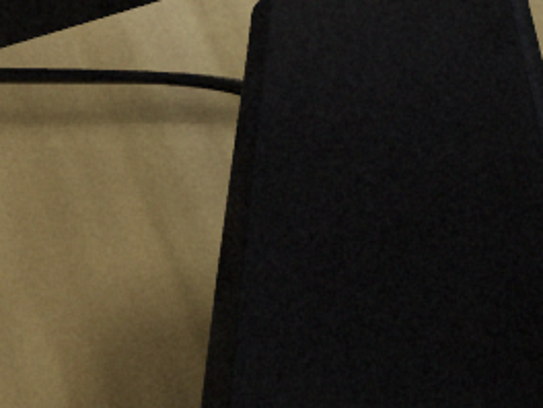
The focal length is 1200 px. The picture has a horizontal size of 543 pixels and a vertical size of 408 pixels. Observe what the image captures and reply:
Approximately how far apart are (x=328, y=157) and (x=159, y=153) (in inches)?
3.47

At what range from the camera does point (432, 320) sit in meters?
0.087

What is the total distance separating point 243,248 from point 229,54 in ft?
0.353

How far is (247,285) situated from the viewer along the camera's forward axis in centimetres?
9.2

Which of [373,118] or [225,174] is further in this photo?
[225,174]

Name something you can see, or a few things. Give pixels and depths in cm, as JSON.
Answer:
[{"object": "black power adapter", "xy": [352, 388], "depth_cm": 8.2}]

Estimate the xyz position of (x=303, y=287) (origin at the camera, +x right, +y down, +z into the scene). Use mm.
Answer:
(2, 6, 91)

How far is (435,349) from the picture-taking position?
8.4cm

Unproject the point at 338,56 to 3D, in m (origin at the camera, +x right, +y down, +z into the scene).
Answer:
(0.007, -0.014, 0.118)

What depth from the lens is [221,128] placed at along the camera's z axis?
0.191 m

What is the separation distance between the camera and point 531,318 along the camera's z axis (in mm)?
86

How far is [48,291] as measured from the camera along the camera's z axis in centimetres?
17.7

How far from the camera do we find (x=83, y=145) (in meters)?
0.191

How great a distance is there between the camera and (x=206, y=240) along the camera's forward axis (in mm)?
180
